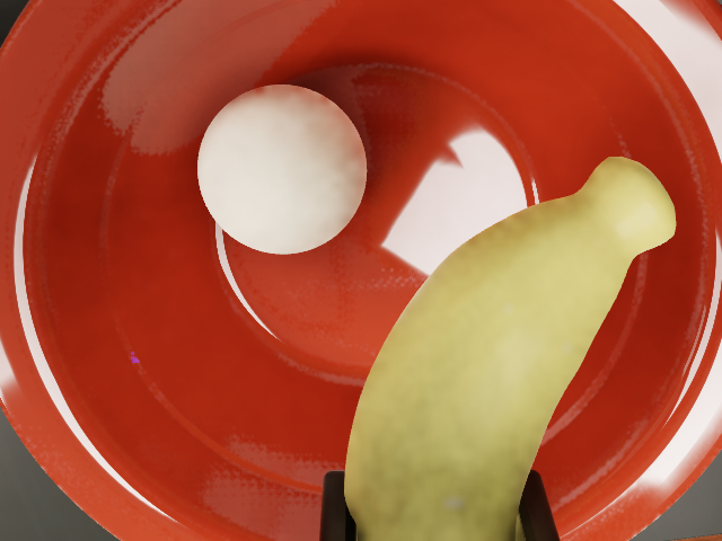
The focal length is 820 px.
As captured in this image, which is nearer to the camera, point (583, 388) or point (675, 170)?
point (675, 170)

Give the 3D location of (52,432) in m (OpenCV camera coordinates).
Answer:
(-0.071, 0.038, 0.190)

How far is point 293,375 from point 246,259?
36mm

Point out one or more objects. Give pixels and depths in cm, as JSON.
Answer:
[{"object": "yellow banana", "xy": [467, 472], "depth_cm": 12.5}, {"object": "white ball", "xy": [274, 150], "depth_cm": 17.4}]

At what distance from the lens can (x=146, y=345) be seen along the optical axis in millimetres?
205

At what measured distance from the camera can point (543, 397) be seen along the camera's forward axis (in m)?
0.125

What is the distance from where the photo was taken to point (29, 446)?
19.1 cm

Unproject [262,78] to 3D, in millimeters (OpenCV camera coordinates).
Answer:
(-24, -46, 197)

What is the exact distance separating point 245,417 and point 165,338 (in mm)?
30

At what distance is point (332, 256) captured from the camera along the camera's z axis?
8.68 inches

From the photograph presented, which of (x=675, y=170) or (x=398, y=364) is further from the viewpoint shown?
(x=675, y=170)

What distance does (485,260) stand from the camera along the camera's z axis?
0.124 metres

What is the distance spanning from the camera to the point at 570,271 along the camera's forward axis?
0.121 metres

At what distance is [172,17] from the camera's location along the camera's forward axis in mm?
160

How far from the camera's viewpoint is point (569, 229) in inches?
4.84

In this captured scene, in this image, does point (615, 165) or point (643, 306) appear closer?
point (615, 165)

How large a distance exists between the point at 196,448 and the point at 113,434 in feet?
0.075
